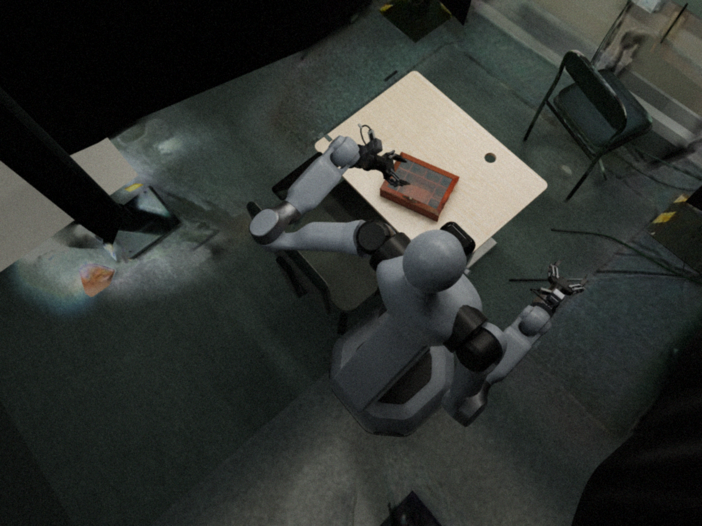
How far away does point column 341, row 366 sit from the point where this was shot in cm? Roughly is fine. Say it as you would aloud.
Two hundred twenty-seven centimetres
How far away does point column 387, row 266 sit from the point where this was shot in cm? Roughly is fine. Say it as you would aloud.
One hundred forty centimetres
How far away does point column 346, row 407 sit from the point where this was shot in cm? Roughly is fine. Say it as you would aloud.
Two hundred forty-one centimetres
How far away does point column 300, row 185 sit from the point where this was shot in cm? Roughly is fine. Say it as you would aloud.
One hundred fifty-nine centimetres
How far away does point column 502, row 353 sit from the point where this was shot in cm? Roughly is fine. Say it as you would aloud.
One hundred thirty-six centimetres
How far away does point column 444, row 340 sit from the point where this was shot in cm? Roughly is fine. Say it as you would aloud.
One hundred thirty-six centimetres
